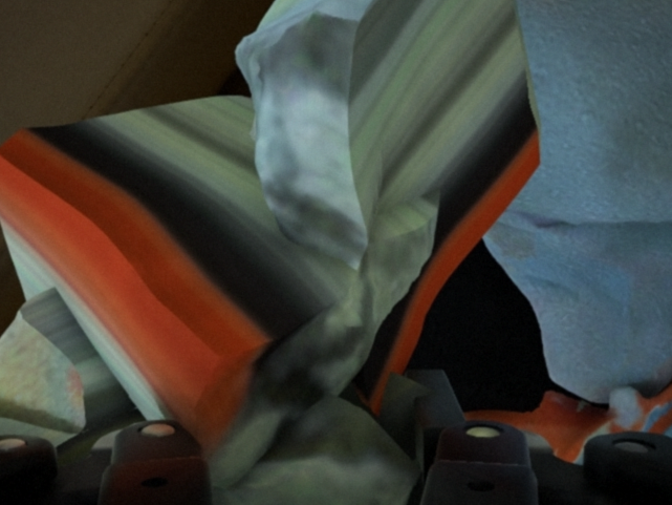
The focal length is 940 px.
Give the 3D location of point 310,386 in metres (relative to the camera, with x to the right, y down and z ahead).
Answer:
(-0.004, 0.020, 0.139)

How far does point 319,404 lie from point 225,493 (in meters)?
0.021

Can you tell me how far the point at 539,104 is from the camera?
0.967 feet

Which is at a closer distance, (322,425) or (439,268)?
(322,425)

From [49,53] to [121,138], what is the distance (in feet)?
0.770

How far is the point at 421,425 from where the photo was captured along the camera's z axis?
0.142 metres

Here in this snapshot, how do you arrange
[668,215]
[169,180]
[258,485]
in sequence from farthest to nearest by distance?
1. [668,215]
2. [169,180]
3. [258,485]

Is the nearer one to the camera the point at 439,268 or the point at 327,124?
the point at 327,124

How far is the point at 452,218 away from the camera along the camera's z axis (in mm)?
174

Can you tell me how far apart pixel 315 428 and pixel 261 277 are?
0.92 inches

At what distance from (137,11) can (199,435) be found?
30.5 cm

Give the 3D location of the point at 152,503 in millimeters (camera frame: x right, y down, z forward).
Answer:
(-18, 25, 94)

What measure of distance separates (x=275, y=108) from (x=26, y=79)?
0.948 feet

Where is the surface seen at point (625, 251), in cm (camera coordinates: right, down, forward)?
(10.7, 0.0, 35.0)

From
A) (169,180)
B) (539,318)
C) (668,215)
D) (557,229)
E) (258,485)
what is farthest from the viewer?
(539,318)

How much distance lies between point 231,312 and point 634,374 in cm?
27.5

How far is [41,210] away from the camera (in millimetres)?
161

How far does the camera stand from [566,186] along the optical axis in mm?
313

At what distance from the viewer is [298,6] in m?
0.147

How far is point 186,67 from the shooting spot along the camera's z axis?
0.483 m

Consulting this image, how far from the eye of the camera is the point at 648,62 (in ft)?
0.988

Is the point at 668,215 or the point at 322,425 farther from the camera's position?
the point at 668,215

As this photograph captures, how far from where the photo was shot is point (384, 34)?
146 millimetres
